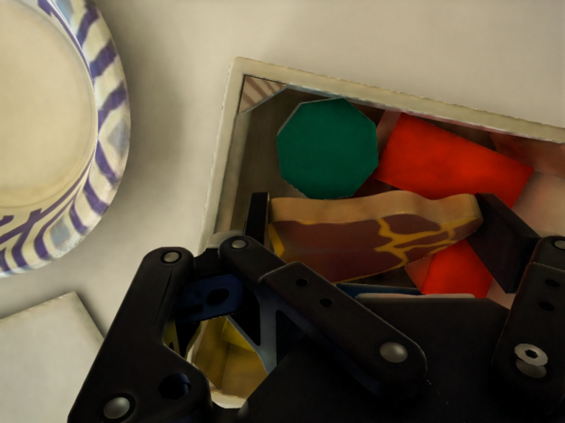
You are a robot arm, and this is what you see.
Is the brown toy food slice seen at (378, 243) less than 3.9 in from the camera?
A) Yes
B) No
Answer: B
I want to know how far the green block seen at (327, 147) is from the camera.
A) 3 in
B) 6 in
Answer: B
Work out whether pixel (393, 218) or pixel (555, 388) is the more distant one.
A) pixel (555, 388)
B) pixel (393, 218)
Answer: B
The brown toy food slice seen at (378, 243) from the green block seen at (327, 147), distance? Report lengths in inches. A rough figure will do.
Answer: 2 in
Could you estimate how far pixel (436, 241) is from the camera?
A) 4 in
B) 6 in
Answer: B
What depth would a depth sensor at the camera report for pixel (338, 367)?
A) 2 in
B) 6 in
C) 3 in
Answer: C
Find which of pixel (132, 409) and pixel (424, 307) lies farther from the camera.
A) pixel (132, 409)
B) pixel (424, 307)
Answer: B
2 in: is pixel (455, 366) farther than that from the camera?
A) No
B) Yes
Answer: B
